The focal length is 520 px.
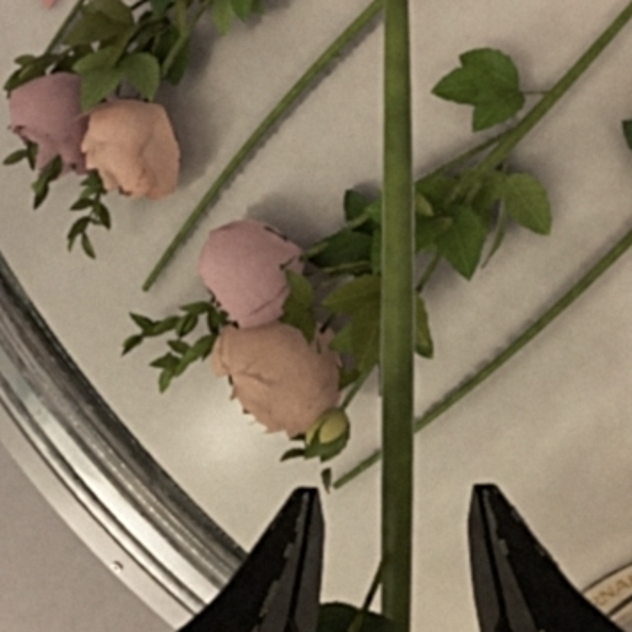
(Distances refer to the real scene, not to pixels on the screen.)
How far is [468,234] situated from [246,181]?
0.131 m

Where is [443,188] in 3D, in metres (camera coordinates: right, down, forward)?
(0.062, -0.062, 0.239)

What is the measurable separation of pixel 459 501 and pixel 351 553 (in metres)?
0.082

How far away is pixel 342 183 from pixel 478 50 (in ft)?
0.327

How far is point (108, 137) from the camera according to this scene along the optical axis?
0.764 ft

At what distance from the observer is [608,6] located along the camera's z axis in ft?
0.684

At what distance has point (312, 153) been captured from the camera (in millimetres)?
268

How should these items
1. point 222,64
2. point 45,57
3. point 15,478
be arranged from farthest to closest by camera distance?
point 15,478 > point 222,64 > point 45,57

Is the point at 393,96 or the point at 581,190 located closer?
the point at 393,96

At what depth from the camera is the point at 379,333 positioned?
228mm

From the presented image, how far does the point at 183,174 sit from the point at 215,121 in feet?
0.120

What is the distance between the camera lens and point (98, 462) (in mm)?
352

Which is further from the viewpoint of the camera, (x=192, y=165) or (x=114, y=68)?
(x=192, y=165)

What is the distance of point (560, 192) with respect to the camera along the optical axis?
9.43 inches

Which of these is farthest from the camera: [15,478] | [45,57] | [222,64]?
[15,478]

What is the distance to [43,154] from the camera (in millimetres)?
256

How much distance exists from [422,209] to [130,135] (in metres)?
0.148

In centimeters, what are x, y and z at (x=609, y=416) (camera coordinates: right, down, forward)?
(16.5, 6.2, 25.8)

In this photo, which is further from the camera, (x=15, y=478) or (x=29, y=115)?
(x=15, y=478)

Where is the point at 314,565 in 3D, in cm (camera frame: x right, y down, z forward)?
(-0.1, 4.4, 8.5)

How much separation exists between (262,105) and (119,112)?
8.0 centimetres

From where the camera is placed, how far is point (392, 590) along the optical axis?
100 mm

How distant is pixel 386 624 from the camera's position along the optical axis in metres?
0.089
